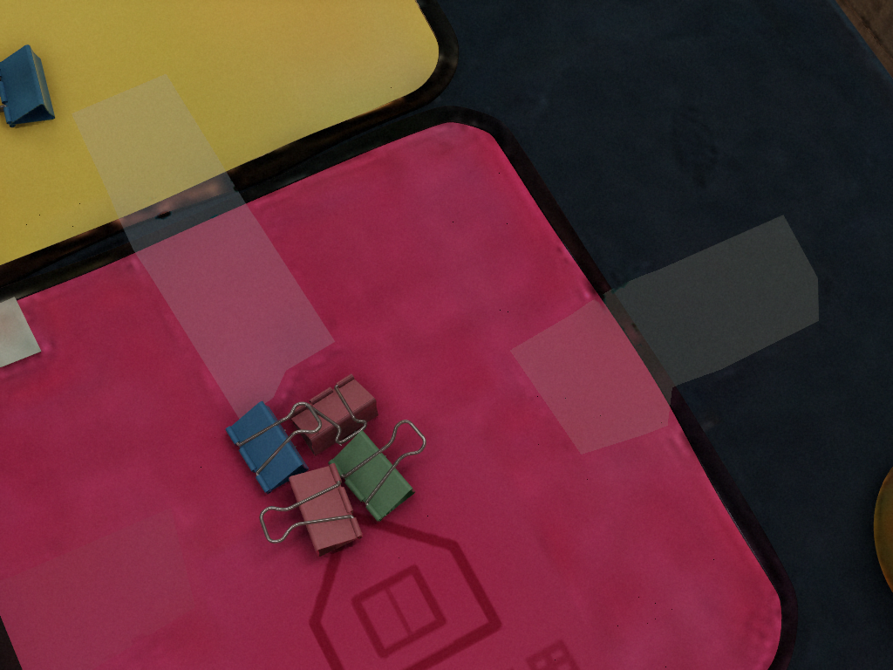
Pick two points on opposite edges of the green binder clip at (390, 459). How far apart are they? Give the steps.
Actual size ≈ 3.8 cm
Endpoints: (352, 492), (422, 432)
Size in pixels = √((422 - 352)² + (492 - 432)²) = 92 px
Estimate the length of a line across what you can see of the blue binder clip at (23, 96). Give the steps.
Actual size ≈ 3.2 cm
Endpoints: (13, 54), (29, 122)
Size in pixels = √((29 - 13)² + (122 - 54)²) = 70 px
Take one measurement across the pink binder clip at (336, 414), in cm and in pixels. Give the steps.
Actual size ≈ 3.3 cm
Endpoints: (302, 437), (369, 393)
Size in pixels = √((369 - 302)² + (437 - 393)²) = 80 px
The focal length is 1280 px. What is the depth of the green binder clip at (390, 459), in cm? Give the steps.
Depth = focal length · actual size / size in pixels = 1280 · 3.8 / 92 = 52.9 cm
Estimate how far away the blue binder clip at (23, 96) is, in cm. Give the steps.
Depth = focal length · actual size / size in pixels = 1280 · 3.2 / 70 = 58.5 cm
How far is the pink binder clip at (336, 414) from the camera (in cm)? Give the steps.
Depth = focal length · actual size / size in pixels = 1280 · 3.3 / 80 = 52.8 cm
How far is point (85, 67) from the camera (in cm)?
58.8
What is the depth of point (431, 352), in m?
0.553
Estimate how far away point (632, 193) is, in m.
0.596
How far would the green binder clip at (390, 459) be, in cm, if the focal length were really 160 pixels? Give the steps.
Depth = focal length · actual size / size in pixels = 160 · 3.8 / 92 = 6.6 cm
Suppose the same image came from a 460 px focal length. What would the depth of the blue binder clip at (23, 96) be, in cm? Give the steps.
Depth = focal length · actual size / size in pixels = 460 · 3.2 / 70 = 21.0 cm
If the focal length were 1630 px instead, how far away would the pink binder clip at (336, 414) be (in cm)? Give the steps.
Depth = focal length · actual size / size in pixels = 1630 · 3.3 / 80 = 67.2 cm
